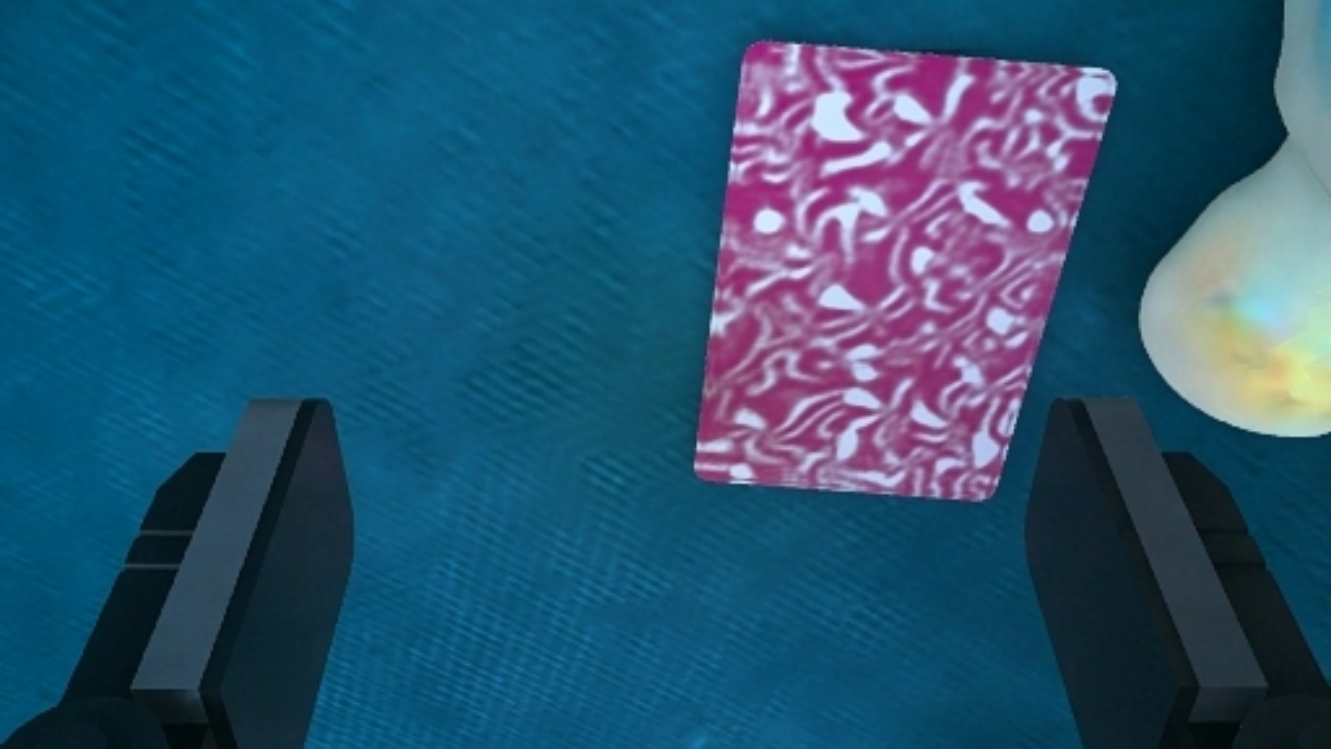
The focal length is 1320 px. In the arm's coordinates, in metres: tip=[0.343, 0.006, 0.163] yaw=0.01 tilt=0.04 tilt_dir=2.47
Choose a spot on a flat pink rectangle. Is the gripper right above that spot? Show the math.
Flat pink rectangle: pixel (895, 367)
Where the gripper would land: (697, 94)
Offset right in the image ≈ 0.035 m
Offset up in the image ≈ -0.050 m
Image right, in the arm's axes = (cos(yaw), sin(yaw)) = (cos(0.01), sin(0.01)) = (1.000, 0.010)
Image up, in the arm's axes = (-sin(yaw), cos(yaw)) = (-0.010, 1.000)
Move = offset right * image right + offset up * image up = 0.035 * (1.000, 0.010) + (-0.050) * (-0.010, 1.000) = (0.036, -0.050) m
Target = tip + move = (0.343, 0.006) + (0.036, -0.050) = (0.379, -0.044) m
Distance to move = sqrt(0.036^2 + (-0.050)^2) = 0.062 m
Lined up (within 0.02 m)? 0.062 >= 0.02, so no
